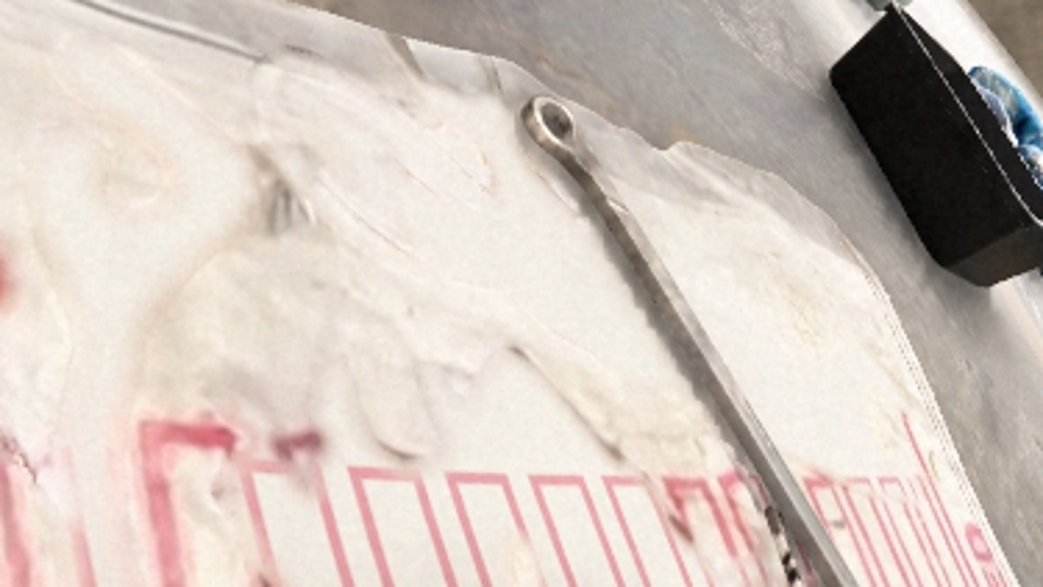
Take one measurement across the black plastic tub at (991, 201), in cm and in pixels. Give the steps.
Physical span ~ 17.1 cm
Edges: (870, 30), (1017, 275)
Span in pixels = sqrt((1017 - 870)**2 + (275 - 30)**2) = 286 px
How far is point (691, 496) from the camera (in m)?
0.263
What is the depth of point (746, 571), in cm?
26.4
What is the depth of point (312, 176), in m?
0.215
